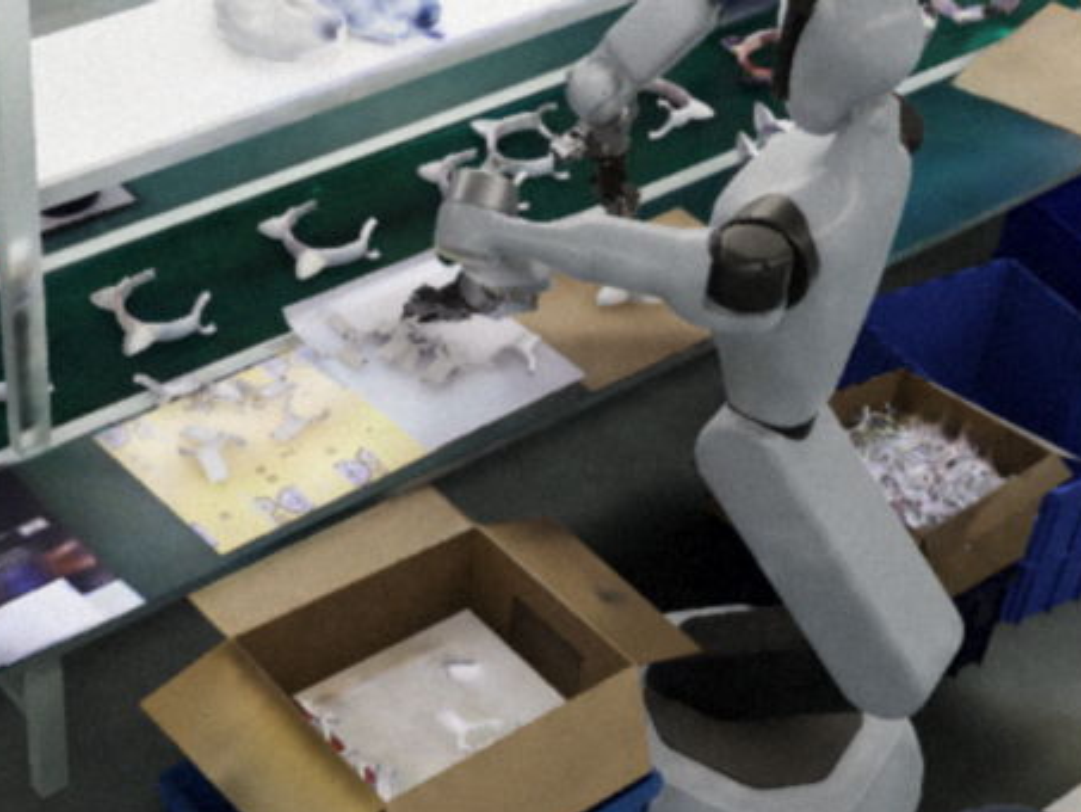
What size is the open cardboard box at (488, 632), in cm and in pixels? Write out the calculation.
True size ≈ 48.6 cm
Edges: (307, 721), (615, 571)
Apparent size = √((615 - 307)² + (721 - 571)²) = 343 px
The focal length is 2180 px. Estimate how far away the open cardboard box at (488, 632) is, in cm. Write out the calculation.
Distance from the camera = focal length · true size / apparent size = 2180 · 48.6 / 343 = 308.9 cm
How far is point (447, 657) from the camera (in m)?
3.085
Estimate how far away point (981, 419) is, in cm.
374.3
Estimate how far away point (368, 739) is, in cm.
295.6
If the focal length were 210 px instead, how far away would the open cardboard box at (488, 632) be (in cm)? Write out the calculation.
Distance from the camera = focal length · true size / apparent size = 210 · 48.6 / 343 = 29.8 cm
